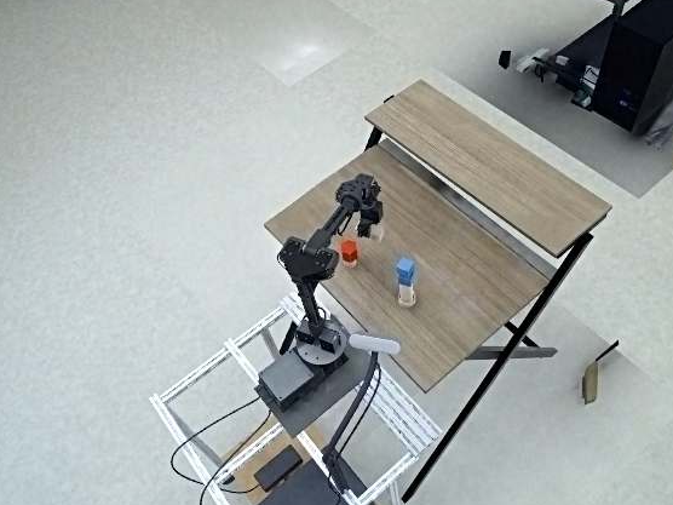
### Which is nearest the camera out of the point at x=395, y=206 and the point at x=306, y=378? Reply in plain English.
The nearer one is the point at x=306, y=378.

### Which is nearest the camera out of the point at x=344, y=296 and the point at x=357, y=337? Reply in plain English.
The nearer one is the point at x=357, y=337.

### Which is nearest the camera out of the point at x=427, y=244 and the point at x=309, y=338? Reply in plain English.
The nearer one is the point at x=309, y=338.

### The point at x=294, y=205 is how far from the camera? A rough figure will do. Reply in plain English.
The point at x=294, y=205 sits about 6 ft away.

